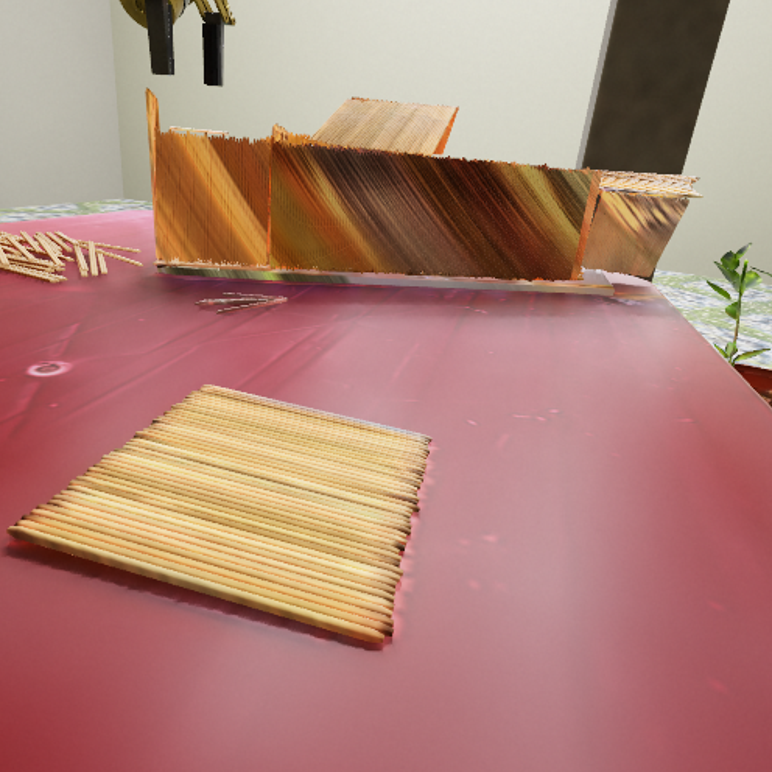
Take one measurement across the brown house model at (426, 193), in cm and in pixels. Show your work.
Real size ≈ 29.1 cm
Endpoints: (151, 181), (687, 205)
Apparent size = √((687 - 151)² + (205 - 181)²) = 537 px
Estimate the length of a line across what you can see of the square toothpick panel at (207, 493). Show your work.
Real size ≈ 6.6 cm
Endpoints: (91, 467), (407, 540)
Apparent size = √((407 - 91)² + (540 - 467)²) = 324 px
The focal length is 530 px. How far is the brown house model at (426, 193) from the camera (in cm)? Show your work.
Distance = focal length · real size / apparent size = 530 · 29.1 / 537 = 28.7 cm
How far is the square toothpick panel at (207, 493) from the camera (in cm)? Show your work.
Distance = focal length · real size / apparent size = 530 · 6.6 / 324 = 10.8 cm
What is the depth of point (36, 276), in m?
0.241
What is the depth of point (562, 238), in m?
0.302
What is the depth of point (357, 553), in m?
0.095
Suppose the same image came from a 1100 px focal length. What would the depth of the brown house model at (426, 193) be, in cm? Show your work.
Distance = focal length · real size / apparent size = 1100 · 29.1 / 537 = 59.6 cm
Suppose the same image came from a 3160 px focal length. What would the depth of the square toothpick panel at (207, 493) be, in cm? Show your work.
Distance = focal length · real size / apparent size = 3160 · 6.6 / 324 = 64.4 cm
